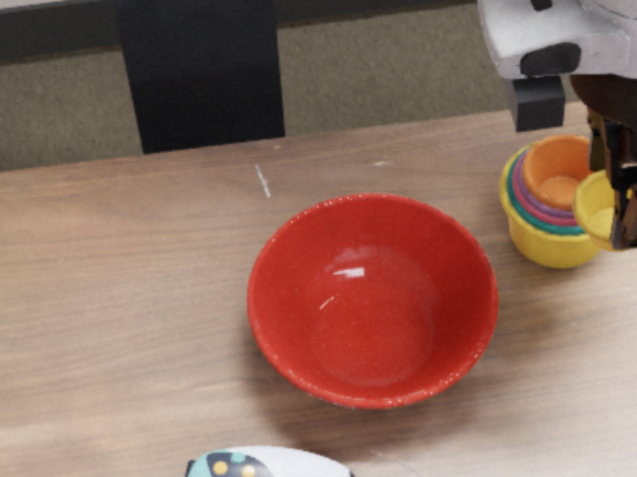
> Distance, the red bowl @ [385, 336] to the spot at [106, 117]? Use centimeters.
Estimated: 132.8 cm.
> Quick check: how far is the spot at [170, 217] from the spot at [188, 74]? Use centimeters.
Looks like 34.0 cm.
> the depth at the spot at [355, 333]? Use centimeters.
107.6 cm from the camera.
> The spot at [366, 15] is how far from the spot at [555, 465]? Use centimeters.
approx 148.5 cm
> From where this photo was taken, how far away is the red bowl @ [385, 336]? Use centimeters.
The depth is 107.4 cm.
